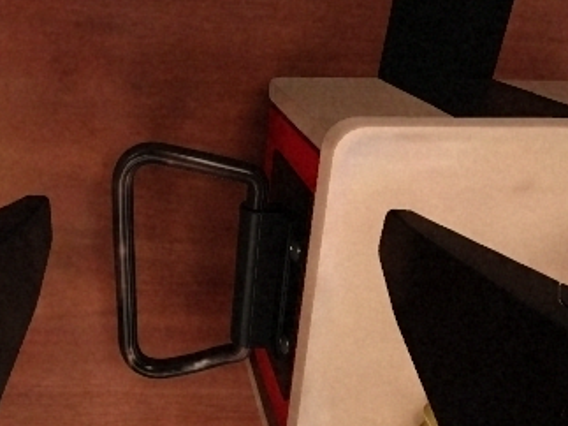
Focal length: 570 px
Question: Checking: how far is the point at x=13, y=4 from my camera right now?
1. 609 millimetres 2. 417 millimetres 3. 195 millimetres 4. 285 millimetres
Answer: 3. 195 millimetres

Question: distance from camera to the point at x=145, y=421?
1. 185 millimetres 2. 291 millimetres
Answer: 2. 291 millimetres

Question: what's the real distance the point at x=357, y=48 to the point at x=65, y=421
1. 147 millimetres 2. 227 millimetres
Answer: 2. 227 millimetres

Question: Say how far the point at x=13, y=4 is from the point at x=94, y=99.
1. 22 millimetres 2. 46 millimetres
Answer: 2. 46 millimetres

